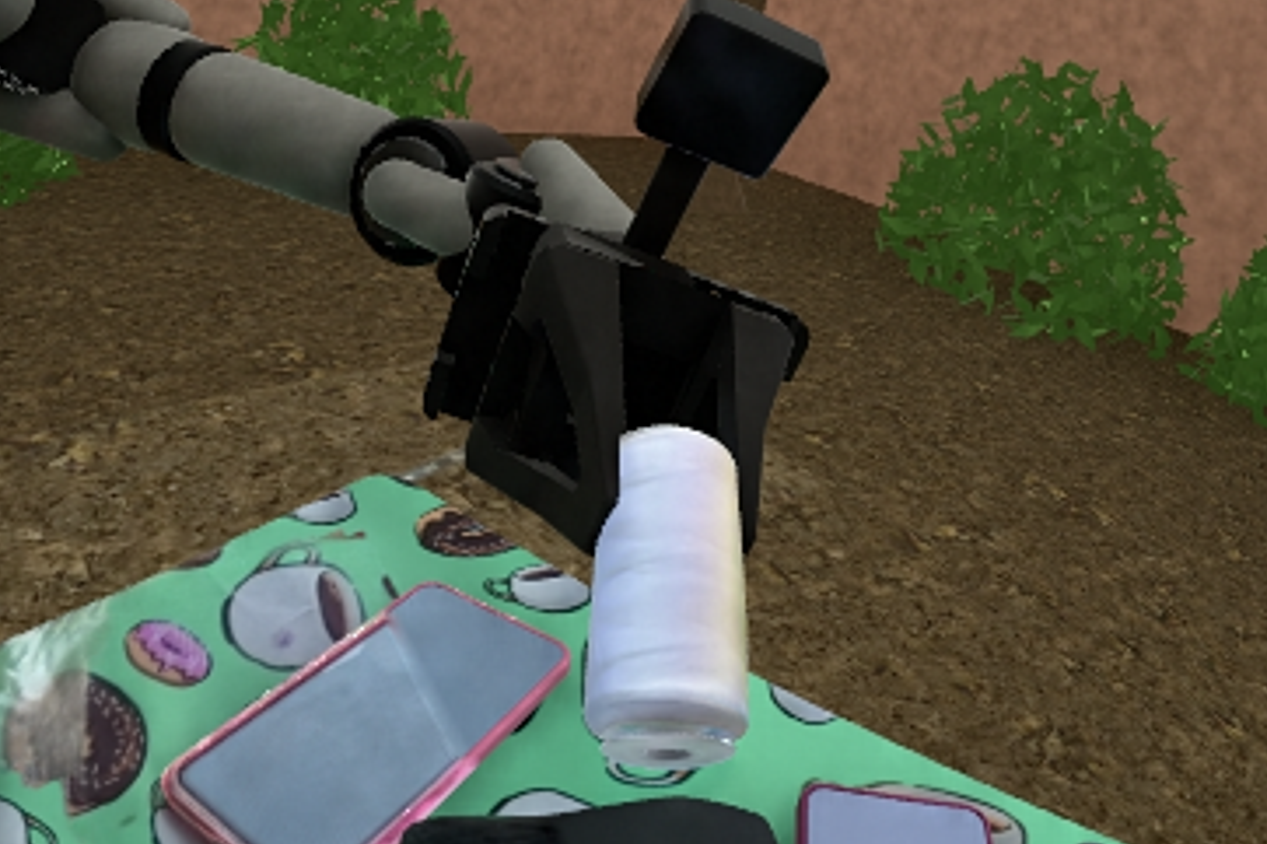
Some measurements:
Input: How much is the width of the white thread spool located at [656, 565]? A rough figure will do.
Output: 3 centimetres
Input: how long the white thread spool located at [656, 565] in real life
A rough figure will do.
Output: 7 centimetres
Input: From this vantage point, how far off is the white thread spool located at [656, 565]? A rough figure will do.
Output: 15 centimetres
